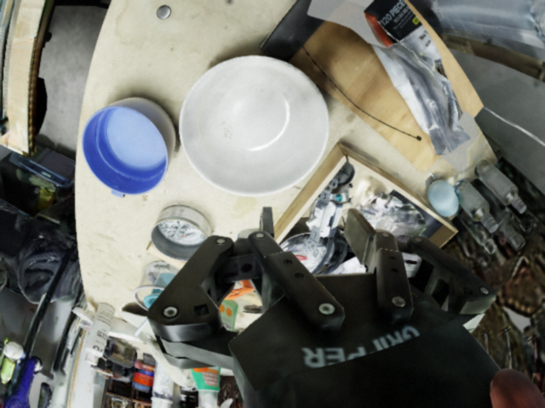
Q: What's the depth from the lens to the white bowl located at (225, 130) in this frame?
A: ~26.6 cm.
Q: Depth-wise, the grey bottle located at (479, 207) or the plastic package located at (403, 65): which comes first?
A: The plastic package.
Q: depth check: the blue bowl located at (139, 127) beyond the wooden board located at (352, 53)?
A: Yes.
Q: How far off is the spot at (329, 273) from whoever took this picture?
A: ~35.5 cm.
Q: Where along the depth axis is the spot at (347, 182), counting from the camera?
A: ~31.3 cm.
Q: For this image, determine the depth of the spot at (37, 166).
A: ~85.5 cm.
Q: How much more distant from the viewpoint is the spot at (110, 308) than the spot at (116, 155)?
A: ~24.7 cm.
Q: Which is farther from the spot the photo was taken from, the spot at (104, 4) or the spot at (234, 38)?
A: The spot at (104, 4).
